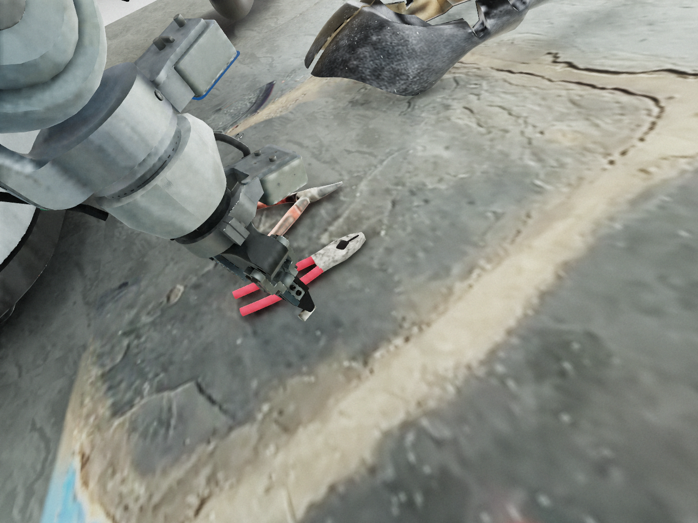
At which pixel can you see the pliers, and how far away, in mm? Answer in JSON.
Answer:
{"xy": [324, 261], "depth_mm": 503}

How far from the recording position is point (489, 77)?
2.228 feet

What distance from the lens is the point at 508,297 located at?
0.41 metres

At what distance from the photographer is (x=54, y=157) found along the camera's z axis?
0.22m

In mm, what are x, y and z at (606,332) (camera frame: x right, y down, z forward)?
(209, 58, 356)

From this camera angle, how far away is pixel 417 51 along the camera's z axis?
25.71 inches

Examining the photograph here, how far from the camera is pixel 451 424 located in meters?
0.35

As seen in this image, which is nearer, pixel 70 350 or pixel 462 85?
pixel 70 350

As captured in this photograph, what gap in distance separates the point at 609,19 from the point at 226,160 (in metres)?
0.66

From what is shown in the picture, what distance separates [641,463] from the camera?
29.0cm

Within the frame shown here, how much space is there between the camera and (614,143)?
496 millimetres

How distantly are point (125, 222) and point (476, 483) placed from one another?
29.7 centimetres

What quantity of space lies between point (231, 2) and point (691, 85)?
1.09 meters

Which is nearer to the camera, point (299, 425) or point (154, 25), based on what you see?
point (299, 425)

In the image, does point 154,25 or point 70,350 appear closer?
point 70,350

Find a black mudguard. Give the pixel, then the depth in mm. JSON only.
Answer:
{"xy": [403, 35], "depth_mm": 643}

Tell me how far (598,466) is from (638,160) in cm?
33.1

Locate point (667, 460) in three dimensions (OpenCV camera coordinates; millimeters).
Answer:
(209, 130, 287)

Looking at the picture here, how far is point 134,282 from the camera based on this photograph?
2.041 feet
